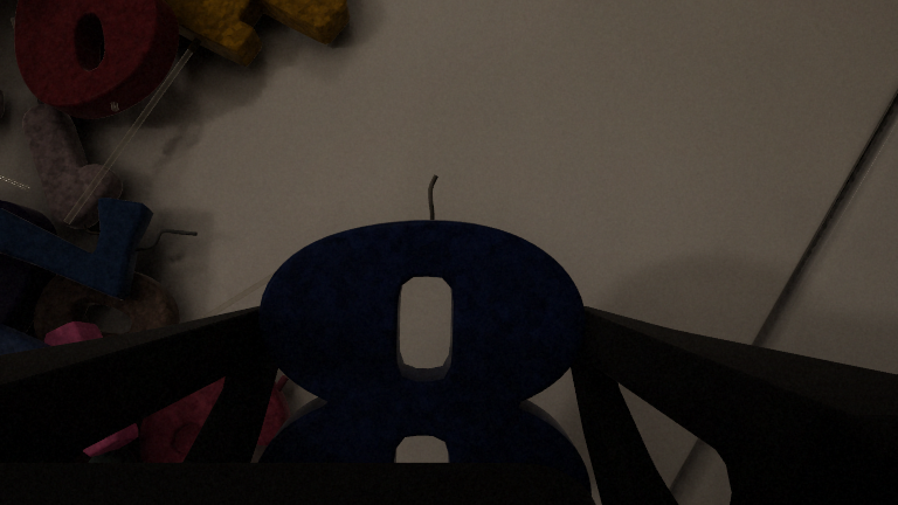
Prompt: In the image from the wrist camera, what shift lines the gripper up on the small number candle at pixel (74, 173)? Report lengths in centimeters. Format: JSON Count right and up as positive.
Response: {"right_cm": -12.5, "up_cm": 1.6}

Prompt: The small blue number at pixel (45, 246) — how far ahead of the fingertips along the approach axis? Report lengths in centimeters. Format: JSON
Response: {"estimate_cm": 5.4}

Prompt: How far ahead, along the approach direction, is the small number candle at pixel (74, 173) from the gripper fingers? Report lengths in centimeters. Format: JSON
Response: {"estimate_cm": 8.1}

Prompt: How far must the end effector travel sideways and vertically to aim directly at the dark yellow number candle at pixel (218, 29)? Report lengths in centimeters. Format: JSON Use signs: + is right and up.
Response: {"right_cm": -7.7, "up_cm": 6.3}

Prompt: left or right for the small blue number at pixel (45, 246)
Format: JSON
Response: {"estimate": "left"}

